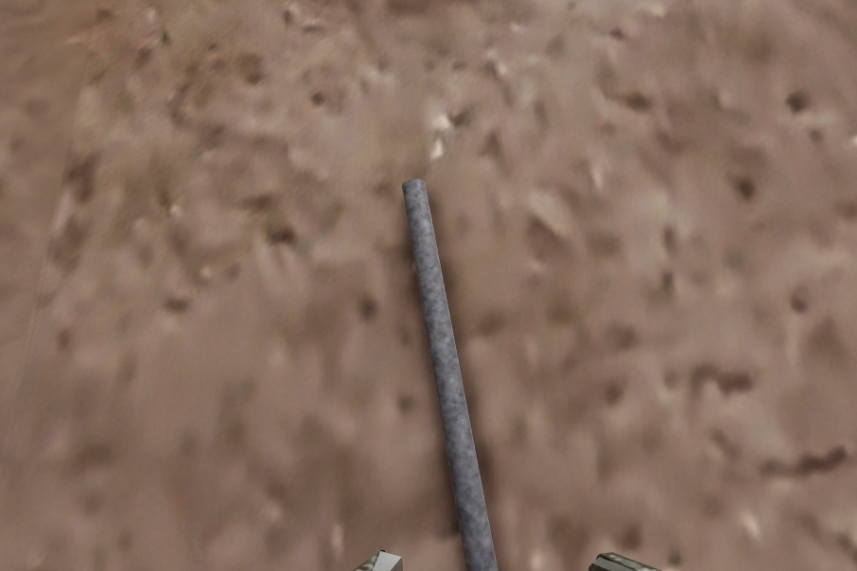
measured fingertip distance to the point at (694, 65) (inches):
9.1
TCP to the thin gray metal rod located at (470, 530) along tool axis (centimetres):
4.4
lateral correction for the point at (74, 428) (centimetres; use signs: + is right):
-14.5
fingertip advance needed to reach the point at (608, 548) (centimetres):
4.6
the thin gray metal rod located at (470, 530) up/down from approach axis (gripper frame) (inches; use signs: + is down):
1.8
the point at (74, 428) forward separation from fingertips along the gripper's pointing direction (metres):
0.070
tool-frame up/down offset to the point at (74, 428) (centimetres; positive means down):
2.6
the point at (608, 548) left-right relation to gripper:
right
